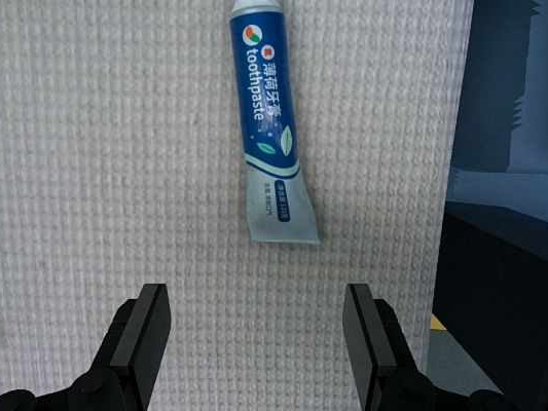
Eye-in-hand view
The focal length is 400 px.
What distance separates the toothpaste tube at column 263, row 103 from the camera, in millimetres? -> approximately 254 millimetres
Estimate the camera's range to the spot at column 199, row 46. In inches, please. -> approximately 11.1 inches
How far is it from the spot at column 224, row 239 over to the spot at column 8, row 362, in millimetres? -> approximately 208 millimetres
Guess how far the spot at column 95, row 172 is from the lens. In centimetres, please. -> approximately 29.7 centimetres
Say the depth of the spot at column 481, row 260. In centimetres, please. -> approximately 44.9 centimetres
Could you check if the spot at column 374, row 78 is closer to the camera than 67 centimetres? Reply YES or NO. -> YES
